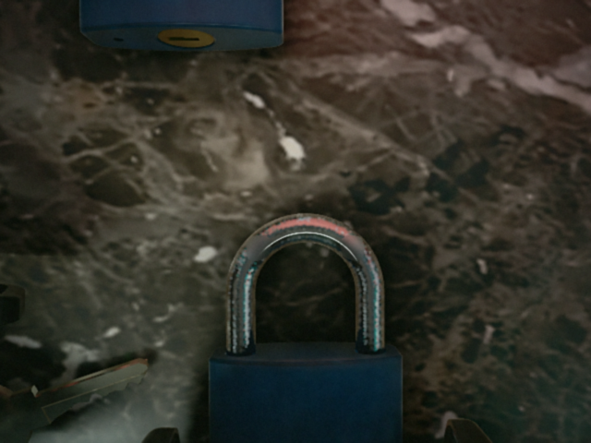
the spot at pixel (8, 113) to the blue padlock at (286, 387) straight line: 3 in
the spot at pixel (383, 236) to the spot at pixel (61, 168) dist: 3 in
sensor-to-blue padlock at (286, 387) distance: 4 in
camera range to the spot at pixel (344, 365): 4 in
distance from the spot at pixel (344, 365) to the spot at pixel (9, 395): 3 in
depth to the spot at pixel (433, 165): 4 in
distance from camera to the spot at pixel (250, 230): 4 in
